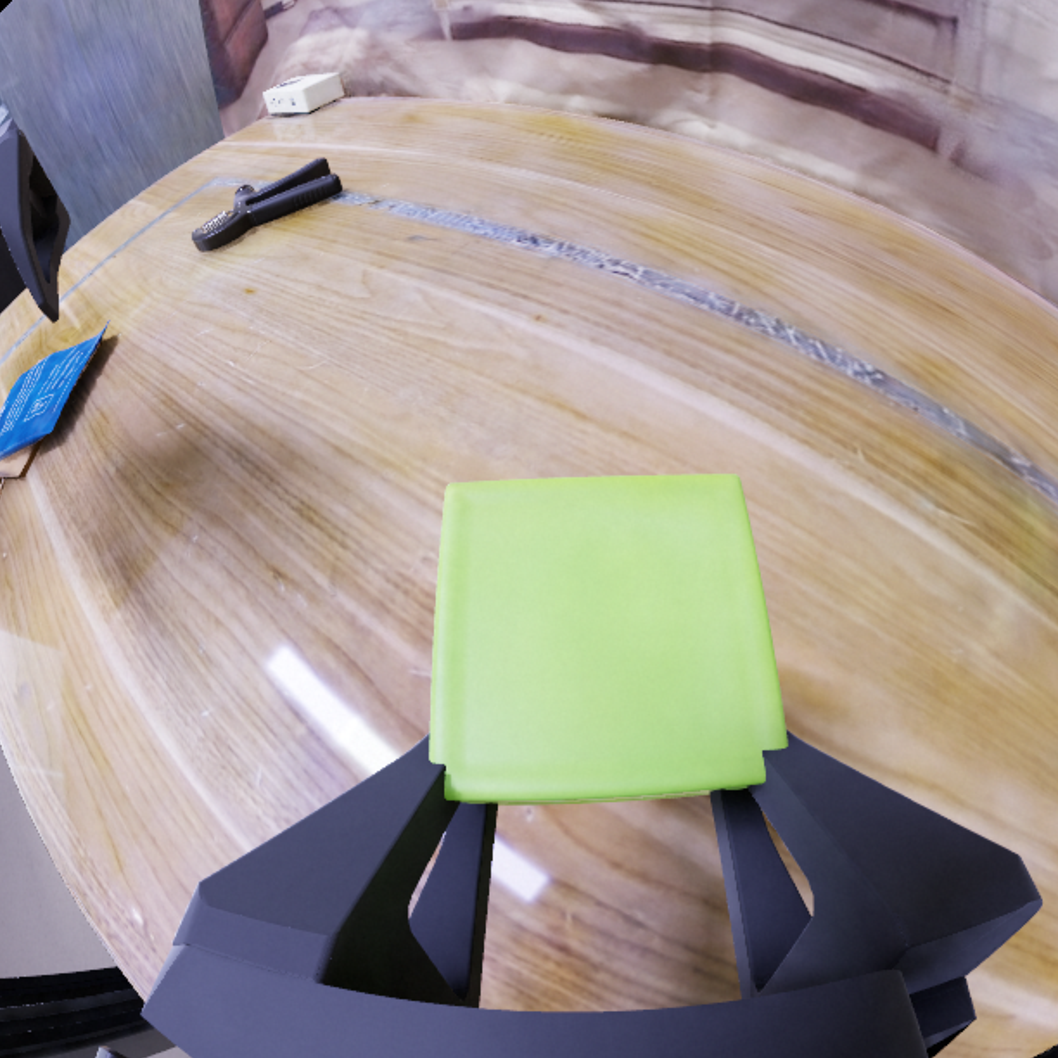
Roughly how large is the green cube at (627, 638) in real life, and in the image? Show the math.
Physical size ≈ 5.3 cm
Edge pixels: (434, 645), (770, 633)
Size in the image = √((770 − 434)² + (645 − 633)²) = 336 px
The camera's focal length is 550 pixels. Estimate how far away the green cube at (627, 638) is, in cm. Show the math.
Distance = focal length × physical size / size in the image = 550 × 5.3 / 336 = 8.7 cm
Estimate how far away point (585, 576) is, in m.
0.089
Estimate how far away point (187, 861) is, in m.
0.163
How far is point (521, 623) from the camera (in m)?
0.085
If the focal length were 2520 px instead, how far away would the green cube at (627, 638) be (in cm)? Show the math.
Distance = focal length × physical size / size in the image = 2520 × 5.3 / 336 = 39.8 cm
